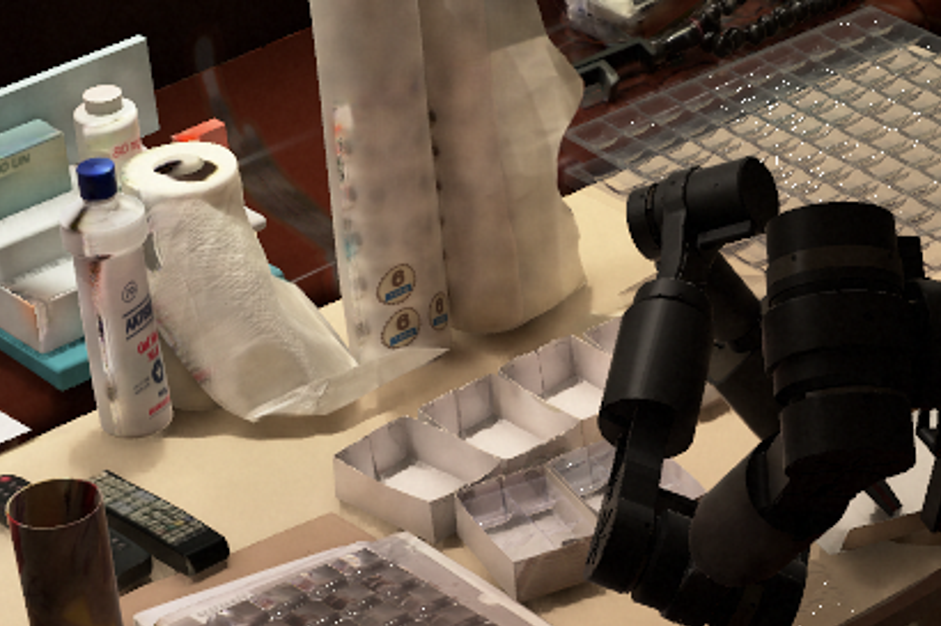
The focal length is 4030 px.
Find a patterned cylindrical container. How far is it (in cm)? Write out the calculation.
Location: (67, 613)
Edges: (23, 597), (116, 582)
Size in pixels = √((116 - 23)² + (597 - 582)²) = 94 px
Physical size ≈ 7.2 cm
Depth = focal length · physical size / size in pixels = 4030 · 7.2 / 94 = 308.7 cm
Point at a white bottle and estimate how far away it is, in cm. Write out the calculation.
Location: (127, 338)
Edges: (93, 158), (134, 440)
Size in pixels = √((134 - 93)² + (440 - 158)²) = 285 px
Physical size ≈ 25.4 cm
Depth = focal length · physical size / size in pixels = 4030 · 25.4 / 285 = 359.2 cm
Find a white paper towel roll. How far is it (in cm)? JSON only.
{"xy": [200, 313], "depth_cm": 344.0}
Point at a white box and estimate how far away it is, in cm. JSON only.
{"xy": [423, 468], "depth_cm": 339.8}
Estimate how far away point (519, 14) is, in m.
3.458
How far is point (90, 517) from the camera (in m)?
3.055
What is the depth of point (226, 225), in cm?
342.7
